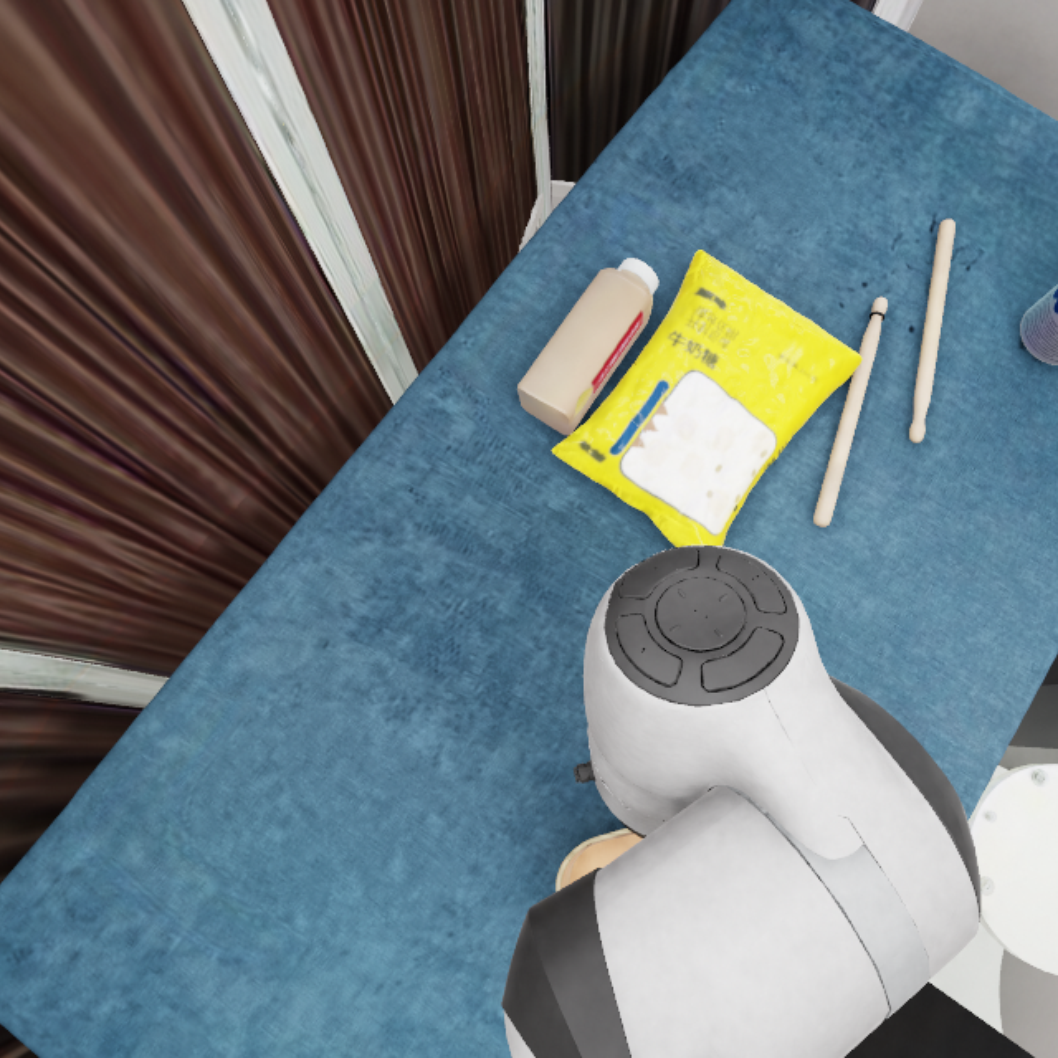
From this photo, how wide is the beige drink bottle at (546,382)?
~0.062 m

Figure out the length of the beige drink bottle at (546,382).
~0.151 m

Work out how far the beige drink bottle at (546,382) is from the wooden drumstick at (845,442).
~0.272 m

